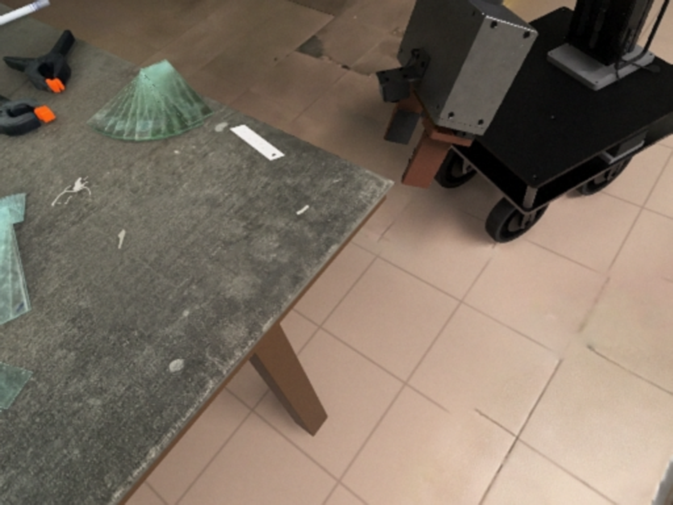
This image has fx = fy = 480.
Q: how far between the white marker pen at pixel x=29, y=8 and the green glass fan at pixel x=153, y=117
Report lengths in mm.
A: 508
Q: Depth reading at the green glass fan at pixel x=153, y=117, in mm?
A: 675
Q: what is distance between the black spring clamp at pixel x=55, y=78 and point x=492, y=144
Report lengths in mm.
A: 869
Q: Is the black spring clamp at pixel x=55, y=78 further away from the camera than the white marker pen at pixel x=29, y=8? Return a boolean.
A: False
